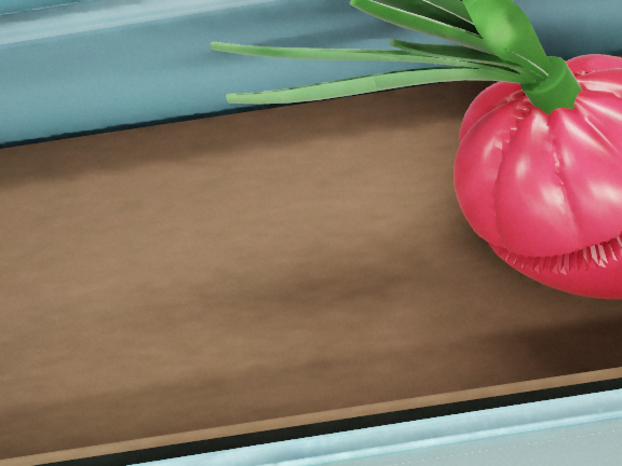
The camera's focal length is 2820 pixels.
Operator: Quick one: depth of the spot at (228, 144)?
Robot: Around 54.8 cm.
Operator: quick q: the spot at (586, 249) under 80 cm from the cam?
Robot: Yep.
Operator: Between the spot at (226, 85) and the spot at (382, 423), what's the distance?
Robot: Around 8.1 cm.
